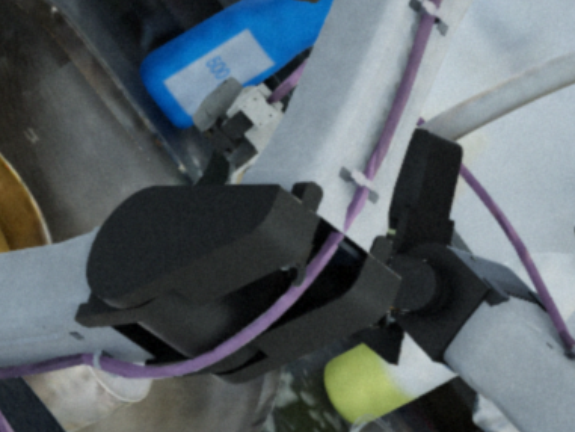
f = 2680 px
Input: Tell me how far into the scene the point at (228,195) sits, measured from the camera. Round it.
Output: 4 feet
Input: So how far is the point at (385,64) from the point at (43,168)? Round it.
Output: 3 feet
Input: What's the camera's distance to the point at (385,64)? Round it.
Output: 4 feet
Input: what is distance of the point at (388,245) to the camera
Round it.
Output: 4 feet
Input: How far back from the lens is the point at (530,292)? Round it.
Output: 5 feet
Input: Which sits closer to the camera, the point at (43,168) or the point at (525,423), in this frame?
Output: the point at (525,423)
